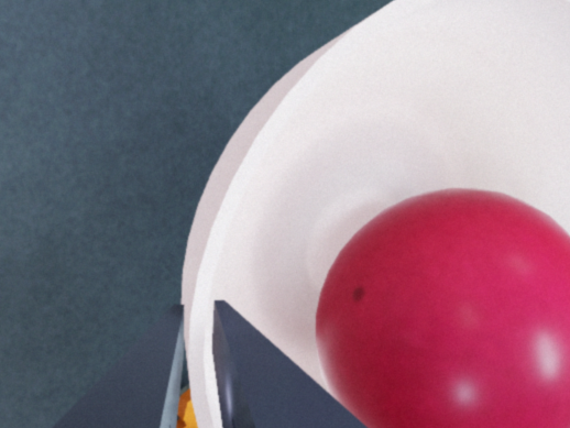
Which has the larger distance to the camera, pixel (309, 277) or pixel (200, 295)? Pixel (309, 277)
If I'm looking through this camera, how far away is pixel (239, 280)? 14 cm
The red ball seen at (408, 306) is how far from the camera? 12 cm
From where this photo was taken, how far away is pixel (506, 11)? 13 cm
Estimate the camera's range to pixel (452, 423). 12 cm
Estimate depth: pixel (545, 248). 12 cm
